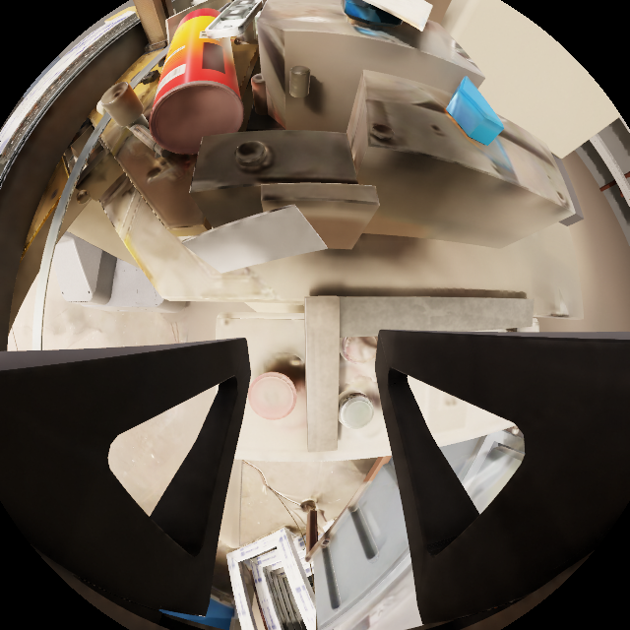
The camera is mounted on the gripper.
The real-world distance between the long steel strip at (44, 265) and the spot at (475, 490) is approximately 25.4 inches.
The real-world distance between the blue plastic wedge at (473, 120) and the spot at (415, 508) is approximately 6.6 inches.
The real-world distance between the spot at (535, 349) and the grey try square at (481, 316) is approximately 8.3 inches.
